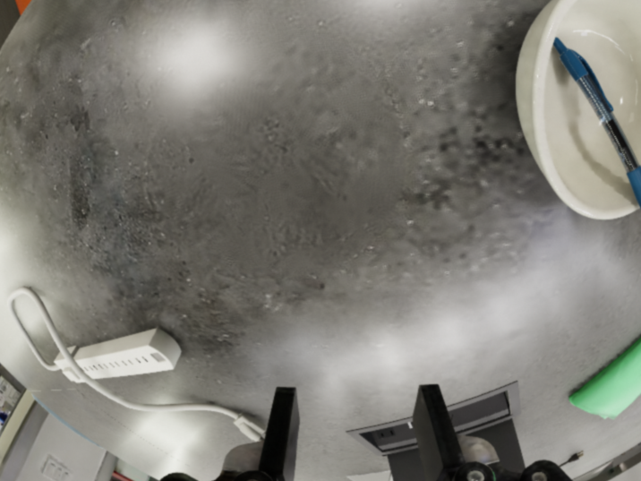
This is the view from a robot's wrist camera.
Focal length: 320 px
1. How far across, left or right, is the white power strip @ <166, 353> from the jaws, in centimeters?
Left 17.1 centimeters
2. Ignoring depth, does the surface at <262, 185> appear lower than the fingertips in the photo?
No
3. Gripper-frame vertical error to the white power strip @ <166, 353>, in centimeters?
Down 9.9 centimeters
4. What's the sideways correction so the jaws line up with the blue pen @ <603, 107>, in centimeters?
Right 14.0 centimeters
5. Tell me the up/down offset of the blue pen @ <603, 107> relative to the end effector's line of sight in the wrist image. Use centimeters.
Up 12.0 centimeters
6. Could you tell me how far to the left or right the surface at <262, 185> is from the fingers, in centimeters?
Left 5.5 centimeters
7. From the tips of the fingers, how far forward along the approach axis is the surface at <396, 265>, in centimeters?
12.4 centimeters
